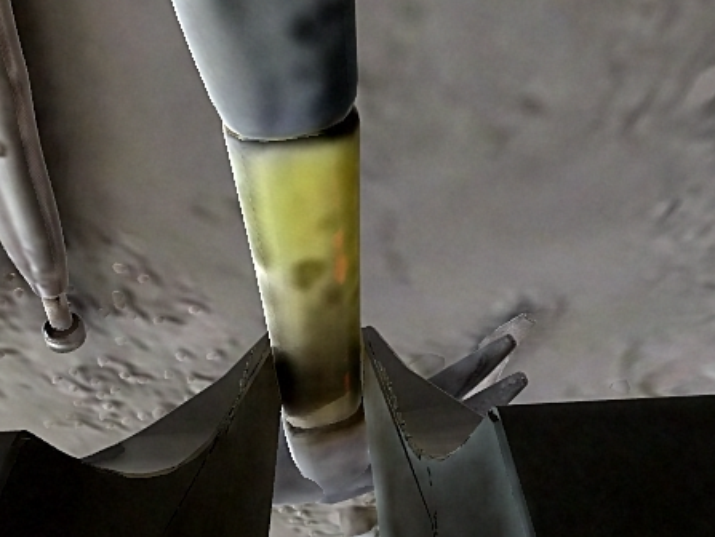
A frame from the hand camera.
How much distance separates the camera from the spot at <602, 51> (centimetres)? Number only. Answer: 14
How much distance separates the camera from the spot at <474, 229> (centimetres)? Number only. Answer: 19
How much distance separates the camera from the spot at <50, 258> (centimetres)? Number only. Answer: 18
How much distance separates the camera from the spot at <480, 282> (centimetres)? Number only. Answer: 21
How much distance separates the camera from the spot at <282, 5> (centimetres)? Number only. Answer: 7
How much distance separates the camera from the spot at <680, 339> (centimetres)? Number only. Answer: 24
